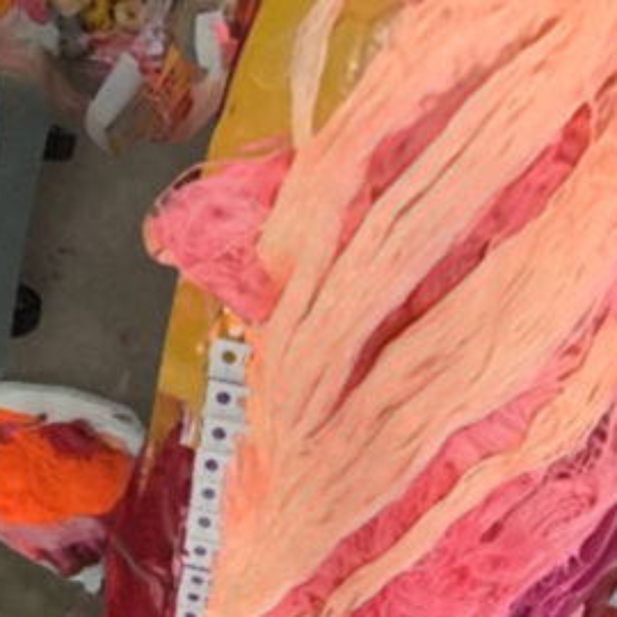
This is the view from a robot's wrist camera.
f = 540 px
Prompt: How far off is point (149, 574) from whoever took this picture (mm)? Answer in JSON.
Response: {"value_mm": 402}

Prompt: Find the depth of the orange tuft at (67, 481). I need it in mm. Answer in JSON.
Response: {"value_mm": 932}

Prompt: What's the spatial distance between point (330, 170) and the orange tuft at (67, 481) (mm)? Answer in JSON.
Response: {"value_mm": 884}

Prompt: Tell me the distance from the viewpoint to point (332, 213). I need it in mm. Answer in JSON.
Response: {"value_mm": 306}

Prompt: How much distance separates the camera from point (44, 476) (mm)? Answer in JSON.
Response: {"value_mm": 911}

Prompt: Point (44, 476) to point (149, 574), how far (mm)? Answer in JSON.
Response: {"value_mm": 636}

